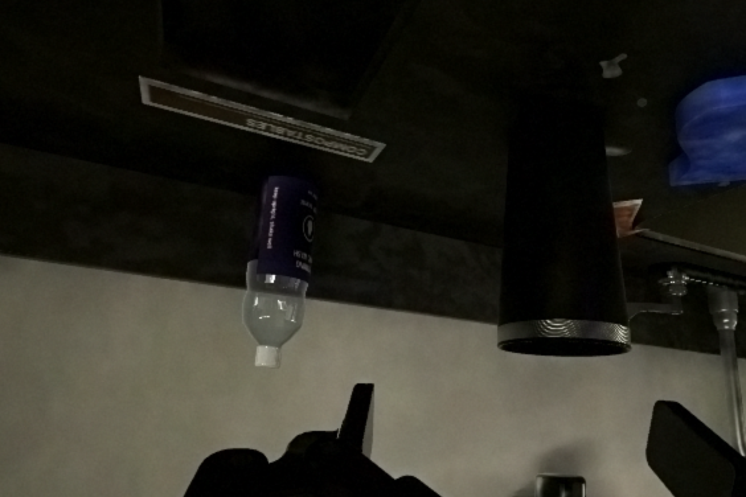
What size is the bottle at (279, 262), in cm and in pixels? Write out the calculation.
Physical span ~ 16.1 cm
Edge pixels: (269, 344), (291, 172)
Apparent span = sqrt((291 - 269)**2 + (344 - 172)**2) = 173 px
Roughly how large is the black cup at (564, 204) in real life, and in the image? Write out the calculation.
Physical span ~ 17.9 cm
Edge pixels: (564, 114), (564, 356)
Apparent span = 356 - 114 = 242 px
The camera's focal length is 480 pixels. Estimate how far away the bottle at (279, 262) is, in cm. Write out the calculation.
Depth = focal length * physical span / apparent span = 480 * 16.1 / 173 = 44.7 cm
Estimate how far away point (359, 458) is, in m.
0.103
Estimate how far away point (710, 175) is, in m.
0.370
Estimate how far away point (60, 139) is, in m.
0.422
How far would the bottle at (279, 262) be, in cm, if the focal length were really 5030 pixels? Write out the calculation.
Depth = focal length * physical span / apparent span = 5030 * 16.1 / 173 = 468.1 cm
